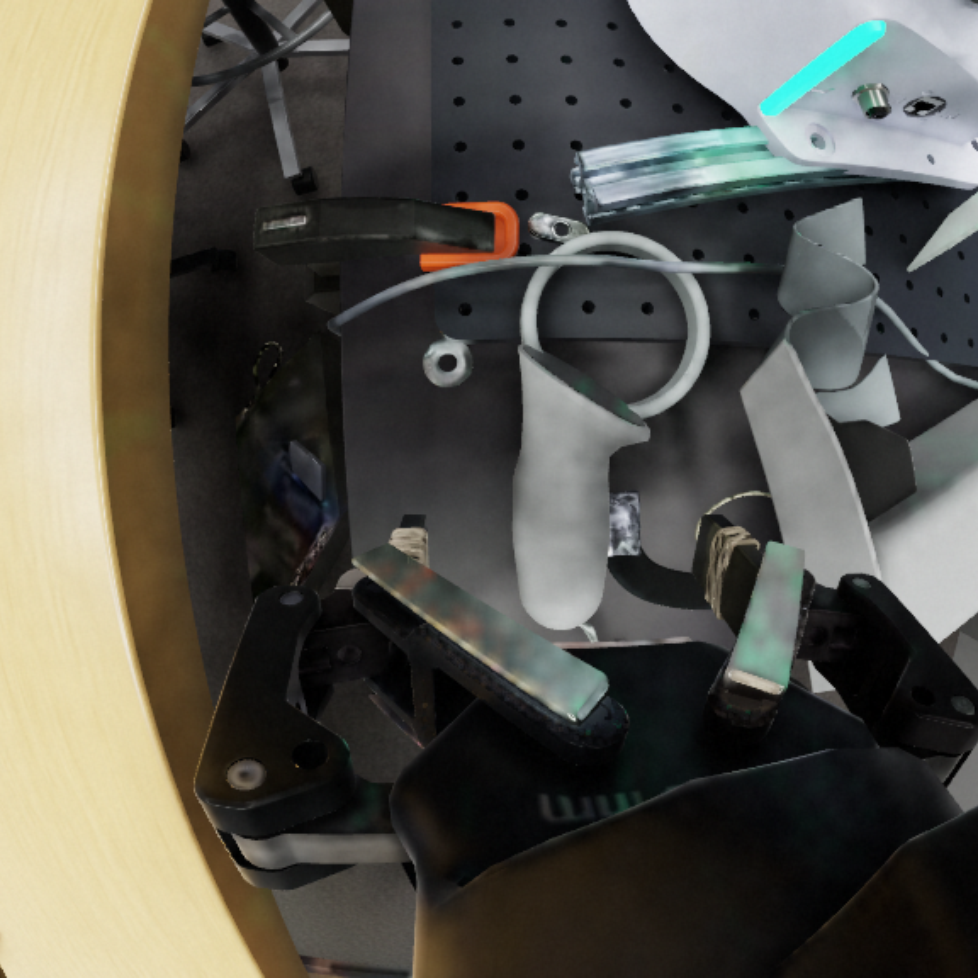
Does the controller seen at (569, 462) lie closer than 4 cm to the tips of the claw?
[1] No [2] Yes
[2] Yes
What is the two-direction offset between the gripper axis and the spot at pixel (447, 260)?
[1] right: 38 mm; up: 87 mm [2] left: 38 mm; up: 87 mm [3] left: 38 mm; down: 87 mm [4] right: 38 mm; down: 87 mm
[2] left: 38 mm; up: 87 mm
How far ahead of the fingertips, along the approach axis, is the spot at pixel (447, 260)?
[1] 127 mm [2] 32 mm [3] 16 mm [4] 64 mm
[4] 64 mm
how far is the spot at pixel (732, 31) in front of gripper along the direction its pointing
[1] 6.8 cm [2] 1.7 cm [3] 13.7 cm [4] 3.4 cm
[4] 3.4 cm
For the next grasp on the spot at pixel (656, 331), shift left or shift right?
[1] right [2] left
[1] right
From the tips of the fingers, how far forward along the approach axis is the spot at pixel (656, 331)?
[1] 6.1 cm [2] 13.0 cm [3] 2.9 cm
[1] 6.1 cm
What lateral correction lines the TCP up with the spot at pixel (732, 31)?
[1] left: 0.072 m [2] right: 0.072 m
[2] right: 0.072 m
